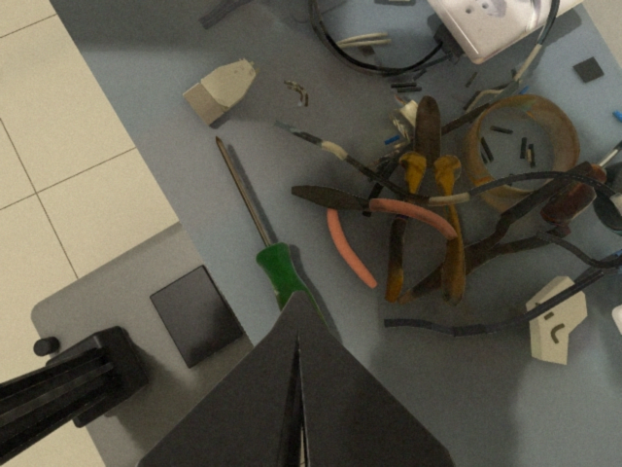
Tell me the distance from the viewpoint to the pink handled pliers seen at (x=334, y=203). -> 23.8 centimetres.
Tell me the distance from the viewpoint to the black cable seen at (x=533, y=175). -> 20.6 centimetres.
Tell me the distance from the viewpoint to the yellow handled wire cutters seen at (x=431, y=132). -> 23.9 centimetres.
Tell me the distance from the viewpoint to the dark grey square seen at (x=593, y=68). -> 26.4 centimetres.
Tell me the distance from the viewpoint to the beige tape roll seen at (x=562, y=145). -> 25.0 centimetres.
